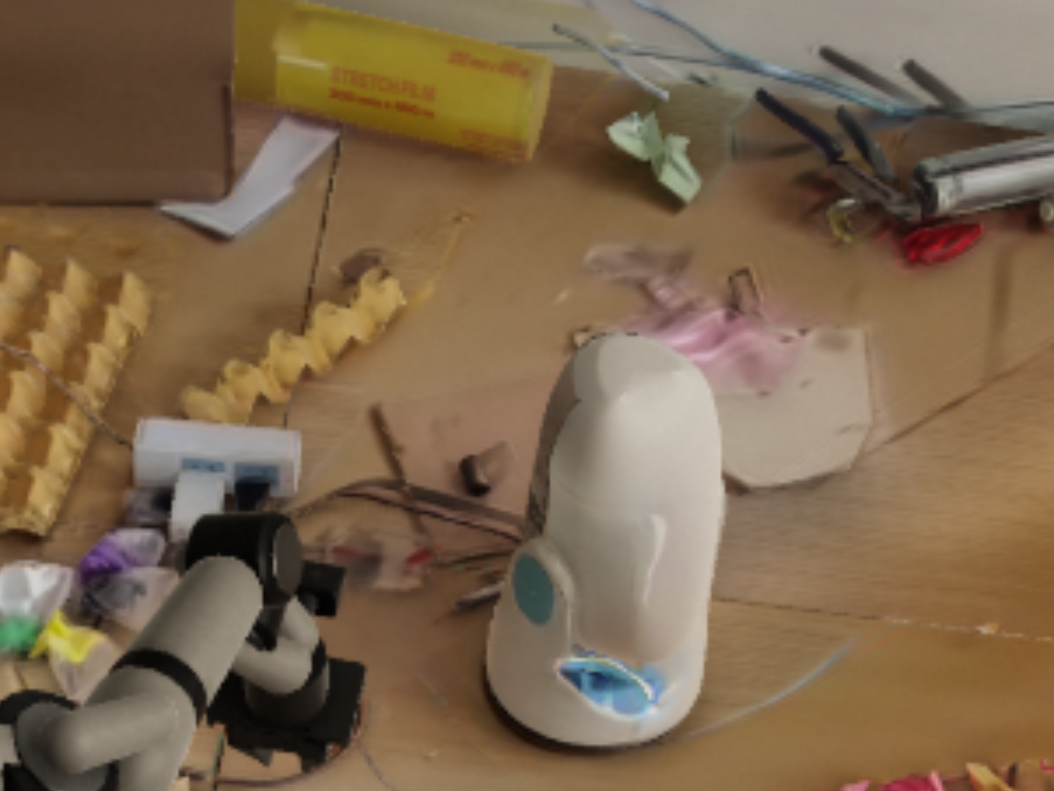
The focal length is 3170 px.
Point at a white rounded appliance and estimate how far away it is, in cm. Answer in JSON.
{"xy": [628, 470], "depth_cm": 228.0}
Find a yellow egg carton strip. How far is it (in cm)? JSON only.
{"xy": [229, 407], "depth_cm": 263.6}
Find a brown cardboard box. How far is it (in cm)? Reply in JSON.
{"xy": [68, 19], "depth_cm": 263.3}
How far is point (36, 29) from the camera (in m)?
2.636
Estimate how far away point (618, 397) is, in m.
2.265
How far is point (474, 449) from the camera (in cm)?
266.7
